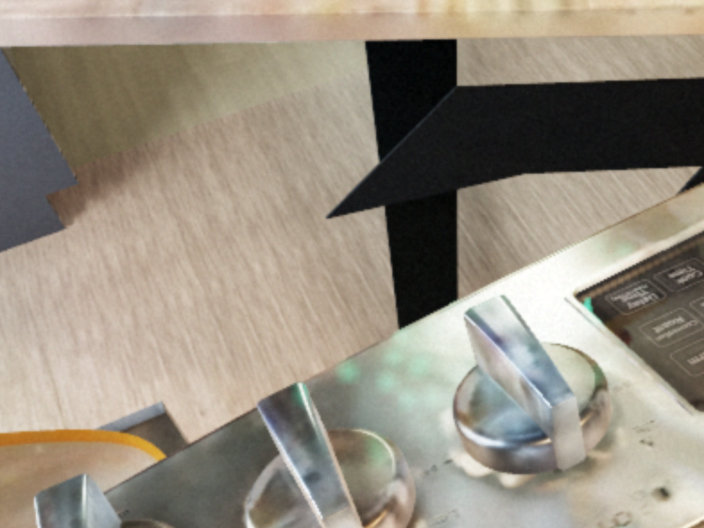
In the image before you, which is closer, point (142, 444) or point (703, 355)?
point (703, 355)

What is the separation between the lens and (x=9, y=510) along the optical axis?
903 millimetres

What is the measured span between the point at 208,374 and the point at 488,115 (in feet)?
3.058

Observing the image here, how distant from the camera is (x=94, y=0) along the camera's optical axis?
49.0 cm

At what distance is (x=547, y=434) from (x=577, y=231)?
4.163 feet

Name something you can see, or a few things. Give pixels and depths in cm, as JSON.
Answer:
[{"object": "range knob", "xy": [518, 394], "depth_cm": 25.2}]

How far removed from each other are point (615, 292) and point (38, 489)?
0.750 metres

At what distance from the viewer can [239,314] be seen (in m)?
1.447

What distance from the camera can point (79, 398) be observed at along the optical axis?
138.7 cm

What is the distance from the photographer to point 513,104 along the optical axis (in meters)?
0.541

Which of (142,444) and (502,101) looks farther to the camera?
(142,444)

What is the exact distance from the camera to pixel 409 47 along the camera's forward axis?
1.874 ft

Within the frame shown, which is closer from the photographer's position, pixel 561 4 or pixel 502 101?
pixel 561 4

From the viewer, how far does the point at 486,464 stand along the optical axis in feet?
0.847

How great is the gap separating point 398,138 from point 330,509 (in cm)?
45.1

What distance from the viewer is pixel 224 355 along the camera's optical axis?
1.401 metres

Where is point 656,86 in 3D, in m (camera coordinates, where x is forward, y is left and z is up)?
(0.520, -0.194, 0.114)

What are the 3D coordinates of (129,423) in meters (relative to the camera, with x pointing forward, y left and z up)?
(0.906, 0.229, -0.167)
